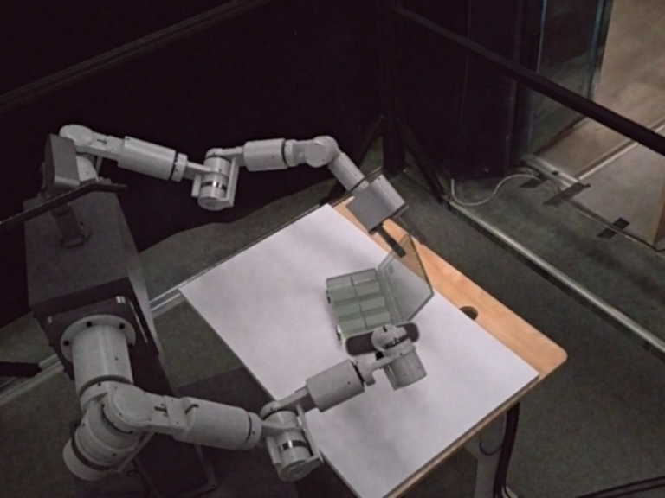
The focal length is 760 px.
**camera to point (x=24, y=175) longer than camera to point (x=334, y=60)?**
nope

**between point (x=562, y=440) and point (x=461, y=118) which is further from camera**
point (x=461, y=118)

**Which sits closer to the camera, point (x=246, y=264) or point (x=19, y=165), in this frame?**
point (x=246, y=264)

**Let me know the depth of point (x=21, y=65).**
roughly 228 centimeters

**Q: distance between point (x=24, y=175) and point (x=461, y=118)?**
roughly 161 centimeters

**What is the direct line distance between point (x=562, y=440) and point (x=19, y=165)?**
roughly 194 centimeters

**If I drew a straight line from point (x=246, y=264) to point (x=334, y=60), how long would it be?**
roughly 131 centimeters

